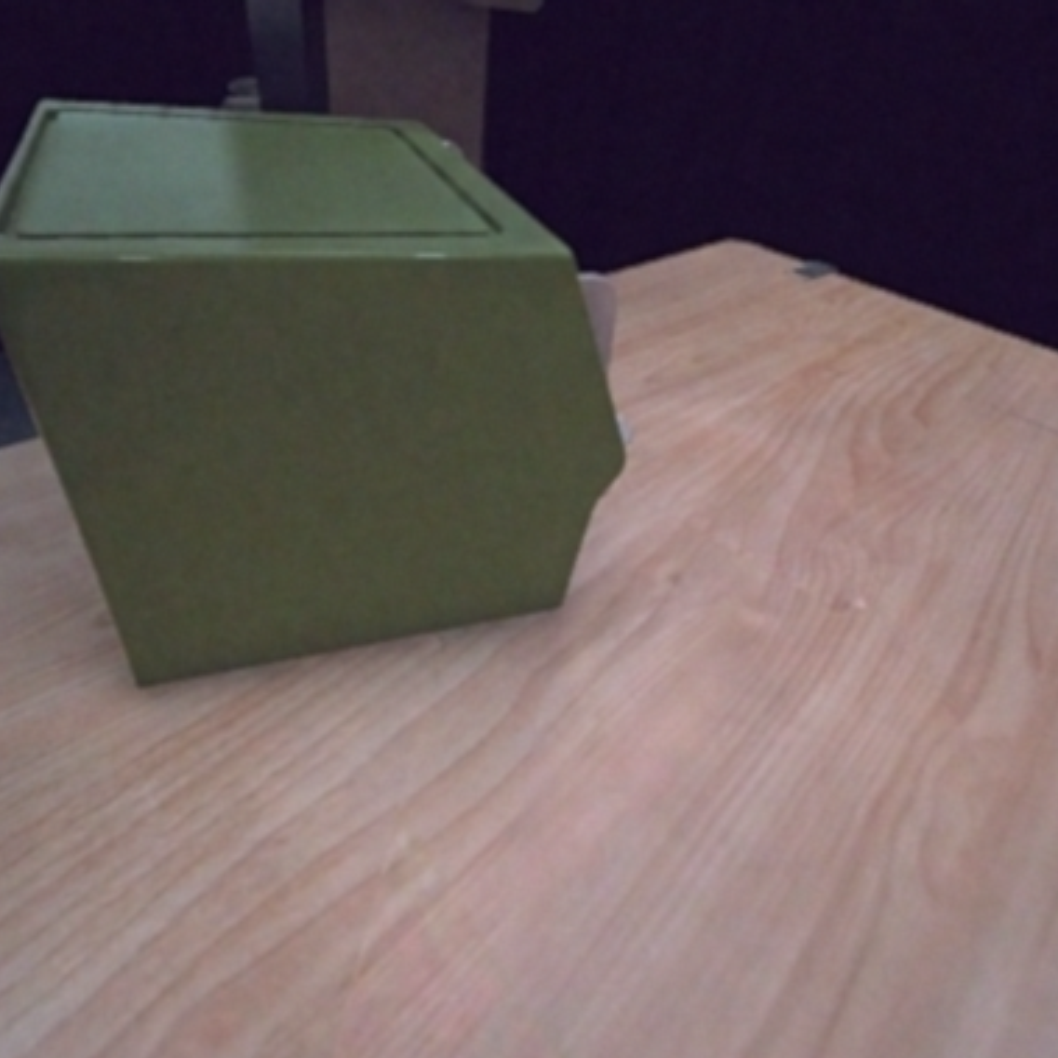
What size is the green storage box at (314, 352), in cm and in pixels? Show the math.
True size ≈ 13.8 cm
Edge pixels: (29, 407), (616, 295)
Size in the image = √((616 - 29)² + (407 - 295)²) = 598 px
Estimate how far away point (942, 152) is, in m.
1.34
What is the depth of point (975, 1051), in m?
0.16
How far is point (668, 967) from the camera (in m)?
0.17
